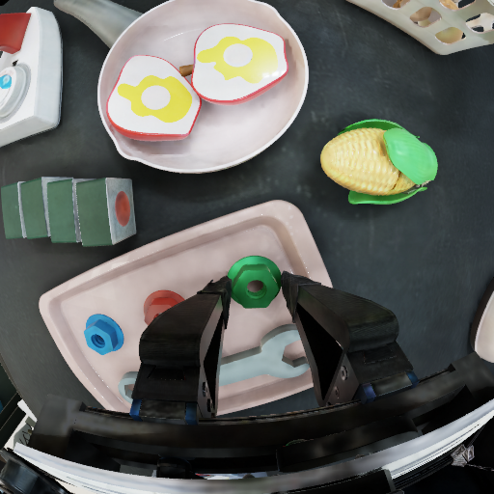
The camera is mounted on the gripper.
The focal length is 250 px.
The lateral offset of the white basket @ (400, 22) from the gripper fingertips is 11.6 cm to the right.
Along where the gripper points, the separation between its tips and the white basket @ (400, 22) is 5.0 cm.
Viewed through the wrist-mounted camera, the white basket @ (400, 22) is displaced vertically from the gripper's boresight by 18.5 cm up.
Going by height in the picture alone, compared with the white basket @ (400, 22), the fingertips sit lower.
